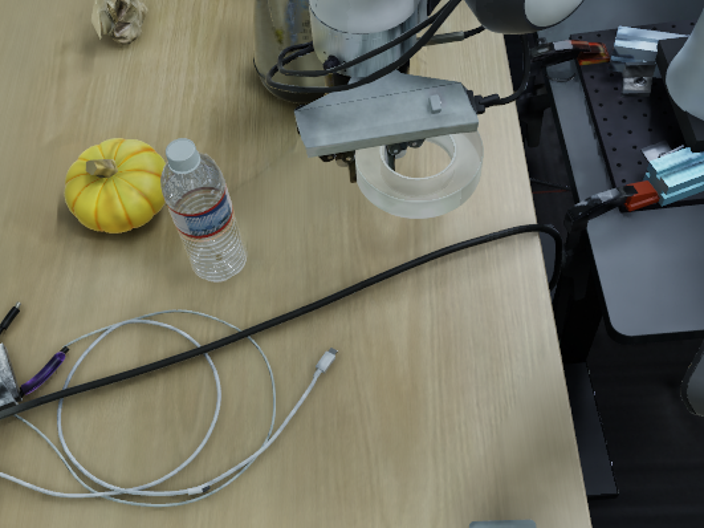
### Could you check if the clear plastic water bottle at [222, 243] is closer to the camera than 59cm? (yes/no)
No.

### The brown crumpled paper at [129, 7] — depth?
111.3cm.

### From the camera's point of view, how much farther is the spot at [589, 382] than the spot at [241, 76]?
54.2cm.

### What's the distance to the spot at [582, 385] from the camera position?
164.0cm.

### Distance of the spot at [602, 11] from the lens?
125.6cm.

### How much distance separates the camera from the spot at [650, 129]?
111.8cm.

